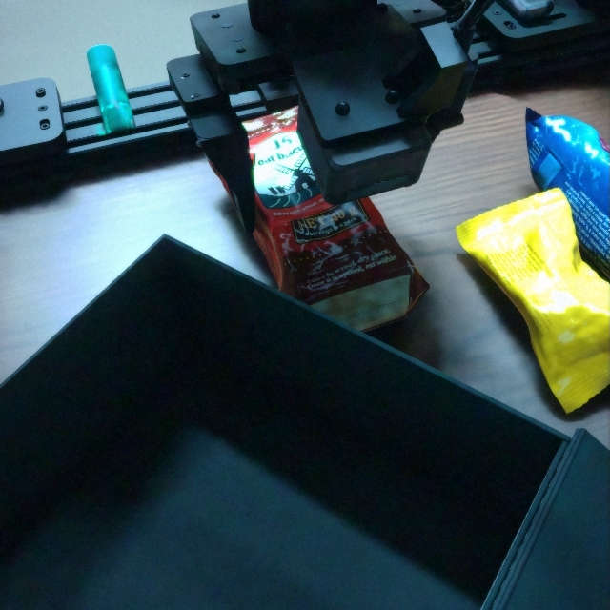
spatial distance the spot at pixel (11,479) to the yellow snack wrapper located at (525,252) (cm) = 26.7
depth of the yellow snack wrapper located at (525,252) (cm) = 36.3
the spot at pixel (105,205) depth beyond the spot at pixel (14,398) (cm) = 17.2
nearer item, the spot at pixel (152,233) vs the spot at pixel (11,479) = spot at pixel (11,479)
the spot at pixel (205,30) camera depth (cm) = 30.5
